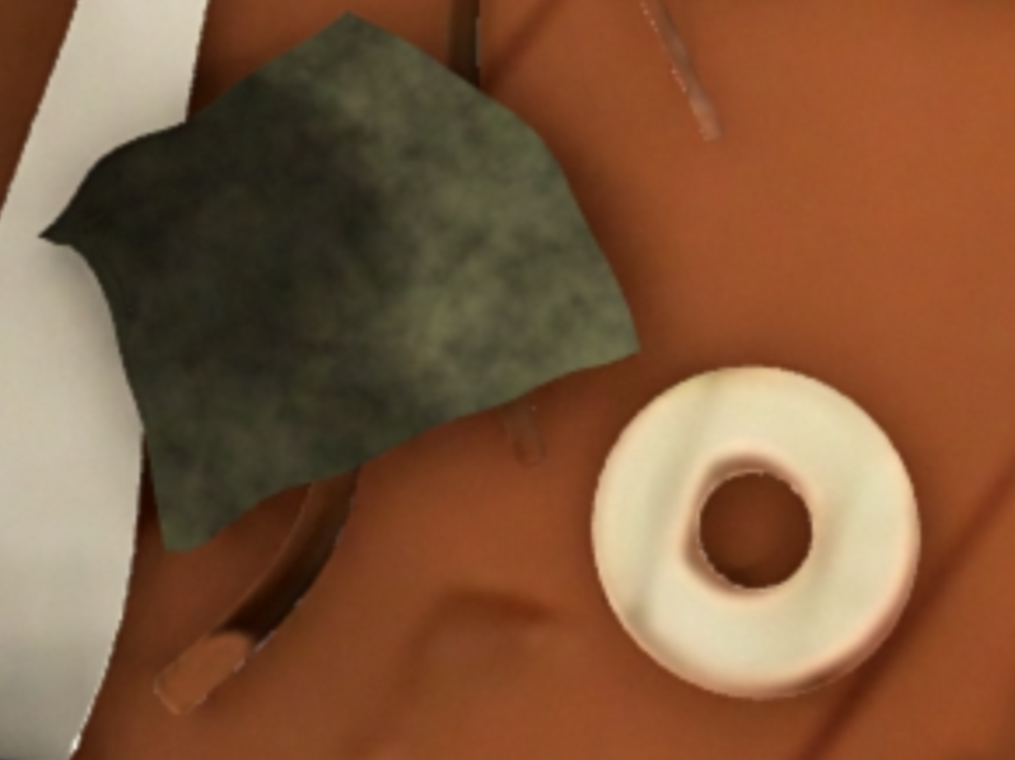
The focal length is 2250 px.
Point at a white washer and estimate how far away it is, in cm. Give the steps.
Position in the image: (645, 502)
Opposite edges: (637, 413), (874, 650)
Span in pixels = √((874 - 637)² + (650 - 413)²) = 335 px
Real span ≈ 3.1 cm
Depth = focal length × real span / span in pixels = 2250 × 3.1 / 335 = 20.8 cm
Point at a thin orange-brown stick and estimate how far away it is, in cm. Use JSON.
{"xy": [663, 29], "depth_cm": 21.9}
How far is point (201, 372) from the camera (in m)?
0.21
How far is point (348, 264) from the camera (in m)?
0.21
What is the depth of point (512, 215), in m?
0.21
